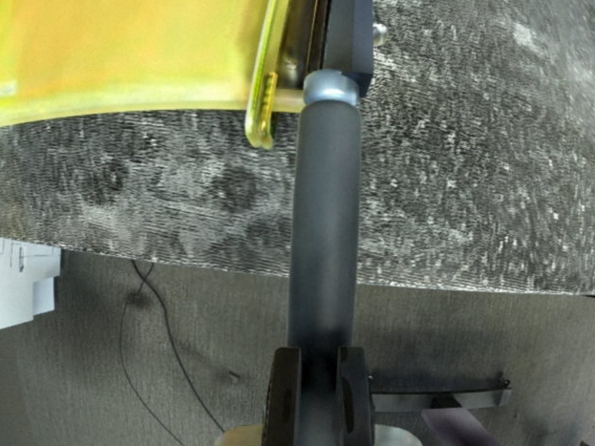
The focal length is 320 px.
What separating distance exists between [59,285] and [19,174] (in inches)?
47.50

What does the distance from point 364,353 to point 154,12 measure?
0.631 feet

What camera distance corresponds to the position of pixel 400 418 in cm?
99.2

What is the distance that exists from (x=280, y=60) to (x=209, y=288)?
1002mm

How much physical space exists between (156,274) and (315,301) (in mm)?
1103

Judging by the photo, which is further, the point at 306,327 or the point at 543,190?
the point at 543,190

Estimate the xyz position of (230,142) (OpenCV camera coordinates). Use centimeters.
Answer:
(-4.0, -4.8, 18.8)

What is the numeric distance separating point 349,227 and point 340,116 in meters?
0.034

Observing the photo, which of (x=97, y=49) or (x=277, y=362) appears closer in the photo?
(x=277, y=362)

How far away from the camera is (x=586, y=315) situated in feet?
3.166

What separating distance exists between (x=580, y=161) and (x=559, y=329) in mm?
1270

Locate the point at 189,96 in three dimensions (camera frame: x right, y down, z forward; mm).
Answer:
(-51, -59, 138)

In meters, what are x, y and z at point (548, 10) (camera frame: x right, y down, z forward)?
(0.221, -0.197, 0.184)

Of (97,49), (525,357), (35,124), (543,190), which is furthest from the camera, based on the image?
(525,357)

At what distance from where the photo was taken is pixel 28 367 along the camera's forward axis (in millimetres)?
1076

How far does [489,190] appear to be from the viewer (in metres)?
0.178

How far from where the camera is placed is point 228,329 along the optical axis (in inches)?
40.91

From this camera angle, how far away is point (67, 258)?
1085 mm

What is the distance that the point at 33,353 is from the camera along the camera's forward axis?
3.534 ft

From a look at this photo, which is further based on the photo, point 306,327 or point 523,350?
point 523,350

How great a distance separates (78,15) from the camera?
0.478 feet

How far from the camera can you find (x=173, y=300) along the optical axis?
1.053 meters

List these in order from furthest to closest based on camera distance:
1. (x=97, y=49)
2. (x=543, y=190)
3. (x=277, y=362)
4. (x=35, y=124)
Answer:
(x=35, y=124), (x=543, y=190), (x=97, y=49), (x=277, y=362)
